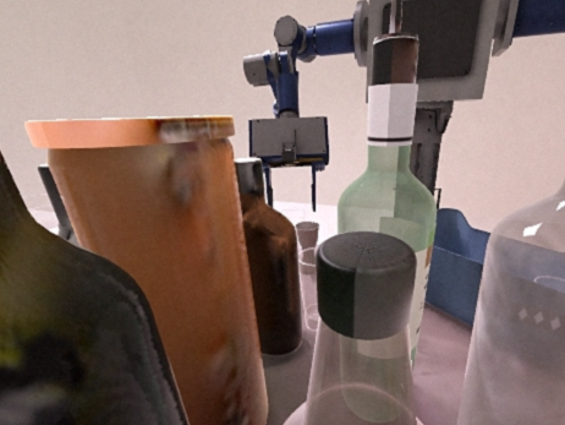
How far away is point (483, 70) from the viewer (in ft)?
1.91

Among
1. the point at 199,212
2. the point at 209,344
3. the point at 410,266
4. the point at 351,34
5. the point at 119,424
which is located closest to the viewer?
the point at 410,266

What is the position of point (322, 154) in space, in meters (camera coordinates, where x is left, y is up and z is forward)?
(-0.091, 0.107, 0.532)

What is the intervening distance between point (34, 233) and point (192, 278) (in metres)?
0.09

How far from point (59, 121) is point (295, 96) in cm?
49.5

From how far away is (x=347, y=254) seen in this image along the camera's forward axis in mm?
72

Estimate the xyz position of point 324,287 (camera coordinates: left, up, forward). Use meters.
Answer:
(-0.013, -0.020, 0.071)

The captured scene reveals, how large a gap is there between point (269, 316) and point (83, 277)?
0.795 ft

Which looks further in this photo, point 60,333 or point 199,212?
point 199,212

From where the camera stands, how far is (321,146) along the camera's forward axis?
536mm

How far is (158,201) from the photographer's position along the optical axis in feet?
0.50

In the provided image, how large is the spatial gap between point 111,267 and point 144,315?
0.02 metres

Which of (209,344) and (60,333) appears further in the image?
(209,344)

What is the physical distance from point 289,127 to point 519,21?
1.905 ft

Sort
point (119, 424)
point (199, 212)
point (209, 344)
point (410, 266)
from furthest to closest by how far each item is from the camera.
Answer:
point (209, 344)
point (199, 212)
point (119, 424)
point (410, 266)

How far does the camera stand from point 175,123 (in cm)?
14.3

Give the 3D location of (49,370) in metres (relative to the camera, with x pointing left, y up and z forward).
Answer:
(0.054, -0.039, 0.075)

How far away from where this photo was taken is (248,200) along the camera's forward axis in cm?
28.9

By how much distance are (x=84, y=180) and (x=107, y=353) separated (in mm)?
92

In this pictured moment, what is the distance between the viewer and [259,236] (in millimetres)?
279

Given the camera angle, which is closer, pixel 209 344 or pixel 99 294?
pixel 99 294

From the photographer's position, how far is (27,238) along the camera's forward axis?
0.285ft

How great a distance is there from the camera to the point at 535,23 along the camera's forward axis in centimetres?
55.0
